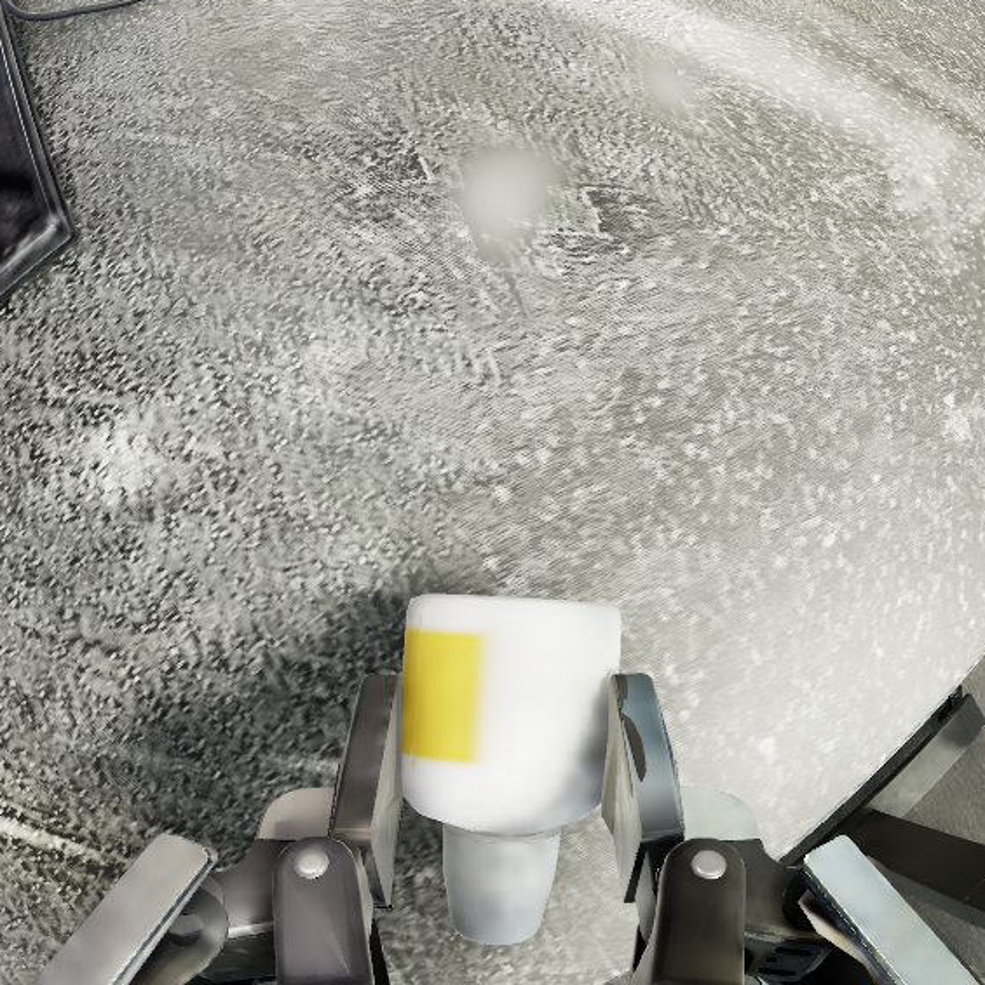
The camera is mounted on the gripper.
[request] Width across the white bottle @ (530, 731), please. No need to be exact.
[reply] 4 cm
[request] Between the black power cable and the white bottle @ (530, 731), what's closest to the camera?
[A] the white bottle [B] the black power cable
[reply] A
